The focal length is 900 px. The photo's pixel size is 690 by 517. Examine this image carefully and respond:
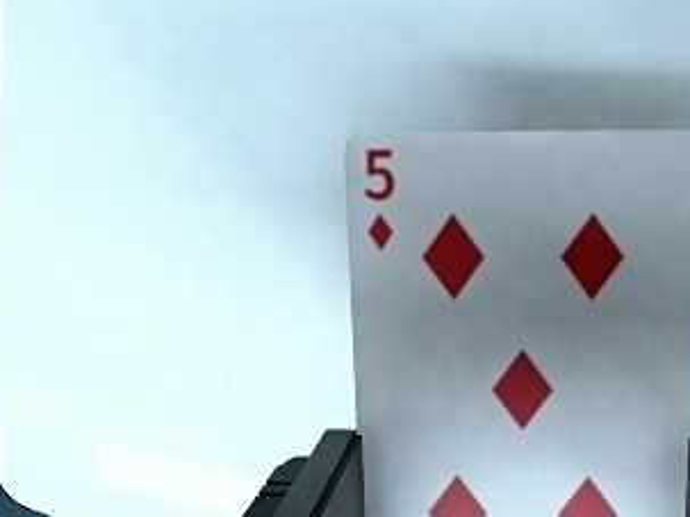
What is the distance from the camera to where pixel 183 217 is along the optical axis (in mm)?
200

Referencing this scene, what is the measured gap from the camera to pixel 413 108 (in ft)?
0.558

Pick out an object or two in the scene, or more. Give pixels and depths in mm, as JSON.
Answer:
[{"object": "card", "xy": [513, 319], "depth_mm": 141}]

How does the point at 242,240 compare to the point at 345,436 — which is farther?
the point at 242,240

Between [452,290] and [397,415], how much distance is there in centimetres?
2.3

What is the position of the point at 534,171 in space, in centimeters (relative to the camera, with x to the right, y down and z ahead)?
(2.9, -1.3, 13.7)

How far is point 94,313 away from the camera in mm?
224

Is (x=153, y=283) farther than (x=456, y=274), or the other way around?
(x=153, y=283)

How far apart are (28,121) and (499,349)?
111 millimetres

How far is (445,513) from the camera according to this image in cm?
14.9

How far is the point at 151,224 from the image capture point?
20.4 cm

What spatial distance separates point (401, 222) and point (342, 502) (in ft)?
0.145

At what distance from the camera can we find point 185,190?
19.6 cm

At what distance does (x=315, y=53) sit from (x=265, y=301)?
0.062 metres

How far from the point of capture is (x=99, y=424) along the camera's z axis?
0.249 metres

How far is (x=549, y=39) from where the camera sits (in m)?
0.155

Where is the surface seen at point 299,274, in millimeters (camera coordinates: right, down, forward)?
(-9, 4, 201)
